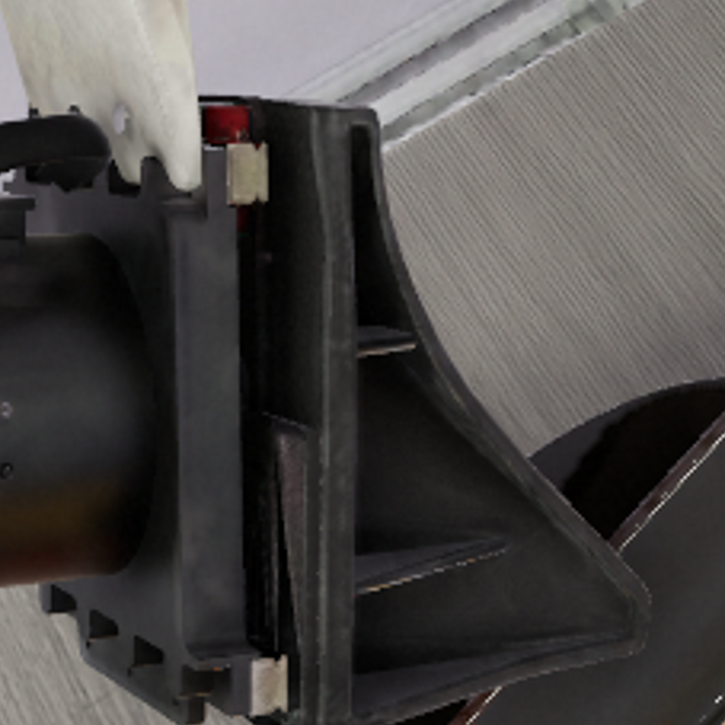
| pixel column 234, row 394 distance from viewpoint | 336 millimeters |
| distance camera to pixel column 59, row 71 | 357 millimeters |
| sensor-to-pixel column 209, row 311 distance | 333 millimeters |
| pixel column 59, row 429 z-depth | 333 millimeters |
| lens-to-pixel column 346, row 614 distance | 349 millimeters |
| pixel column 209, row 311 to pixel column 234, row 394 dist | 14 millimeters |
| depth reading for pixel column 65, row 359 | 335 millimeters |
